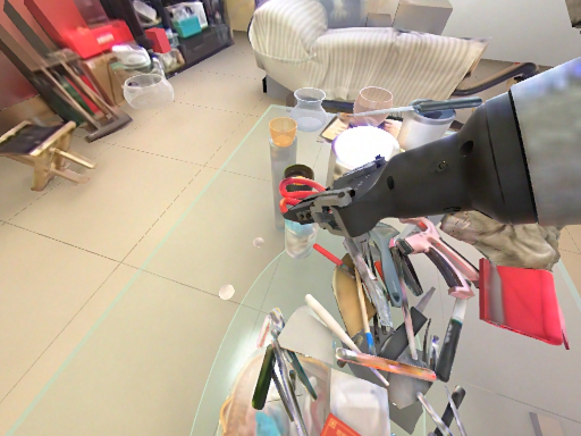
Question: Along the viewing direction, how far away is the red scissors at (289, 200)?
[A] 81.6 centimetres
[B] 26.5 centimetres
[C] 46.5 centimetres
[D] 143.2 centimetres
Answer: B

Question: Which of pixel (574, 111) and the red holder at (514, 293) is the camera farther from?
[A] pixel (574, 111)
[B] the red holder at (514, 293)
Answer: B

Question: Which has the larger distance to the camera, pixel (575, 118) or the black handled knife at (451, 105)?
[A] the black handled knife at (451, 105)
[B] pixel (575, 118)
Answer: A

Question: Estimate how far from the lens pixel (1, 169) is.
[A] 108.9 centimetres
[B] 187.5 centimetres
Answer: A

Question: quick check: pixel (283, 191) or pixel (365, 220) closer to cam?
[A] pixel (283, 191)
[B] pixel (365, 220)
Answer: B

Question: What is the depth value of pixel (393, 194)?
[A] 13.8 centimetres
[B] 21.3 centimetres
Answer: A

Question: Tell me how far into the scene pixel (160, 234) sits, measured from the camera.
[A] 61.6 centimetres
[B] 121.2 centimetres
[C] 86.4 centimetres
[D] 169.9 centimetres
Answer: C

